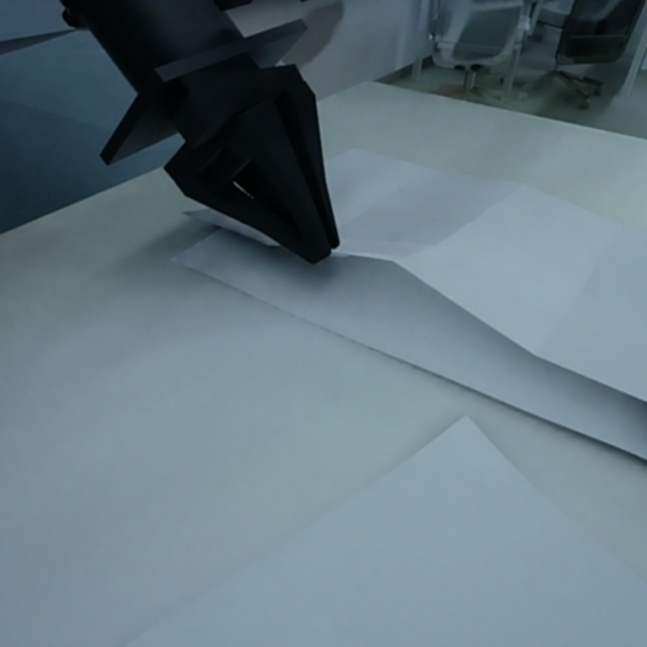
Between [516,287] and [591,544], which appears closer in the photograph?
[591,544]

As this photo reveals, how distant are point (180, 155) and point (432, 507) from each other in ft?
0.63

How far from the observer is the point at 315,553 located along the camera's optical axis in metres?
0.18

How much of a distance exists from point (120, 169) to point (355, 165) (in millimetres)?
555

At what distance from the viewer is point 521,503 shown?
0.20 meters

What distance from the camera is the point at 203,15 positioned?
0.23m

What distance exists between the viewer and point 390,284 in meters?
0.31

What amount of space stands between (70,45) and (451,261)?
3.655 ft

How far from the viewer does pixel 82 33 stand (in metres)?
1.17

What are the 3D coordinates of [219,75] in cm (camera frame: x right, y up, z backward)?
(-4.4, 10.4, -22.5)

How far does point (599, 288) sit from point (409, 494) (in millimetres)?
187

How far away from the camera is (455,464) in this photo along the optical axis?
0.692 feet

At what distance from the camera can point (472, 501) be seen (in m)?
0.20

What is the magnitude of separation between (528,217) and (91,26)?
0.28m

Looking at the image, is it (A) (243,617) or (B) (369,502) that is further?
(B) (369,502)

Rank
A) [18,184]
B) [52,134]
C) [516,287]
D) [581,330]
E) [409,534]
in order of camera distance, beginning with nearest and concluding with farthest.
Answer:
[409,534], [581,330], [516,287], [52,134], [18,184]

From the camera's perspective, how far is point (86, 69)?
957mm

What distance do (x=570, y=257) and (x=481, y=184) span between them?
0.343 feet

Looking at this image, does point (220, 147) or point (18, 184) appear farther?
point (18, 184)

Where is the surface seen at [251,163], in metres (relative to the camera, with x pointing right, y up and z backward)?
(-0.038, 0.084, -0.282)

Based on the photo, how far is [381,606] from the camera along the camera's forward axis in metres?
0.17

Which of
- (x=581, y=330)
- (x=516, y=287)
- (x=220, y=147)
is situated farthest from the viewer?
(x=516, y=287)

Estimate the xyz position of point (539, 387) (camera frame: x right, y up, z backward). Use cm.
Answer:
(10.0, -3.0, -24.8)
